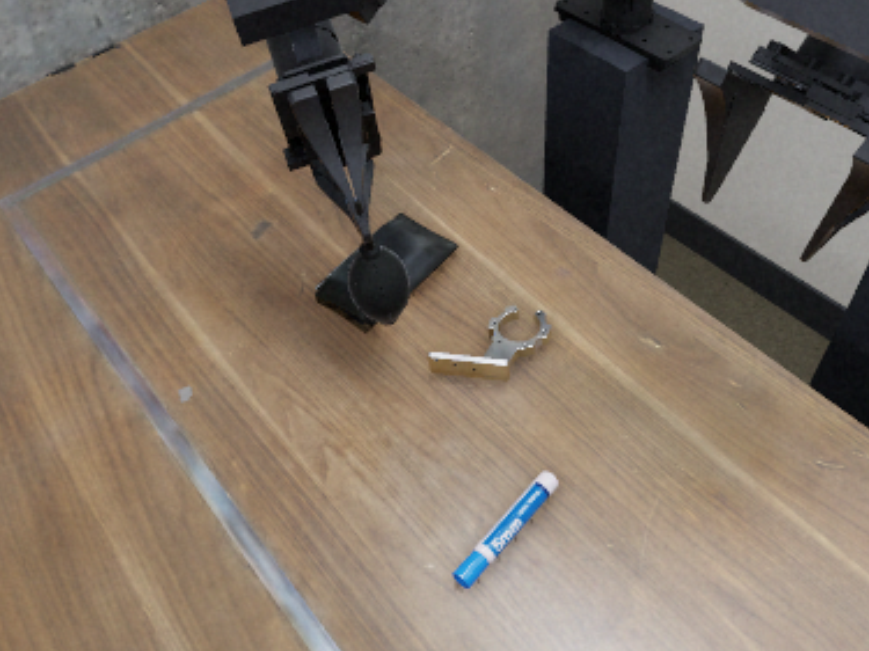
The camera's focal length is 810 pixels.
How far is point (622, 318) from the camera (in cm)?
77.9
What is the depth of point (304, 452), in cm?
73.4
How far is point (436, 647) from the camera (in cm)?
61.6
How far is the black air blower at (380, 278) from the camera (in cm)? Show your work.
Real span ~ 5.8 cm
Endpoints: (363, 313), (394, 252)
Span in pixels = sqrt((394 - 363)**2 + (313 - 252)**2) = 68 px
Distance from the camera = focal length * real span / span in pixels = 810 * 5.8 / 68 = 69.1 cm
